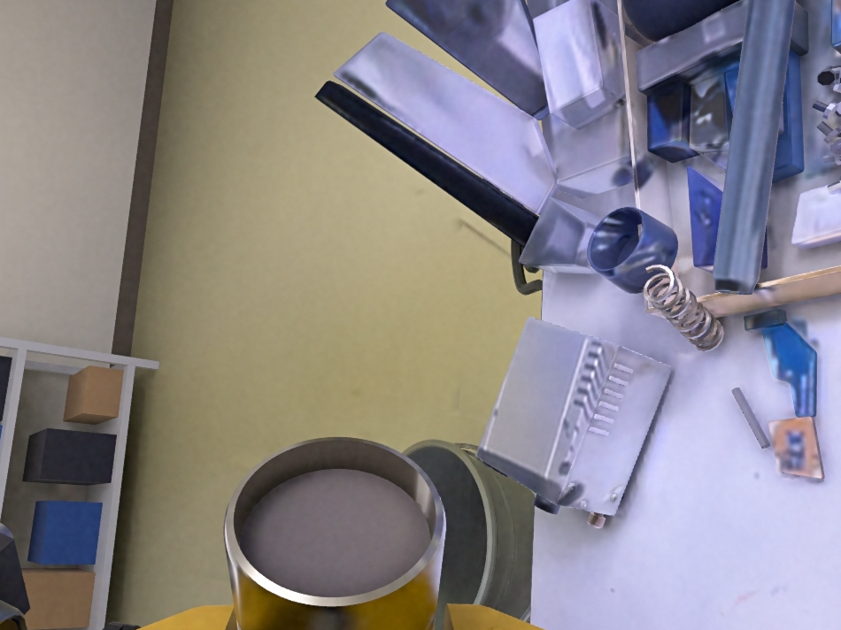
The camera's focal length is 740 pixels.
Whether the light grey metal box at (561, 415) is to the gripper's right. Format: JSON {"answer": true}
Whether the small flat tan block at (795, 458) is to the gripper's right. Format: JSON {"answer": true}
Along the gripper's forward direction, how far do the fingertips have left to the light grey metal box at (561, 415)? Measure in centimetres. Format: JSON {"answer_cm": 19.7}
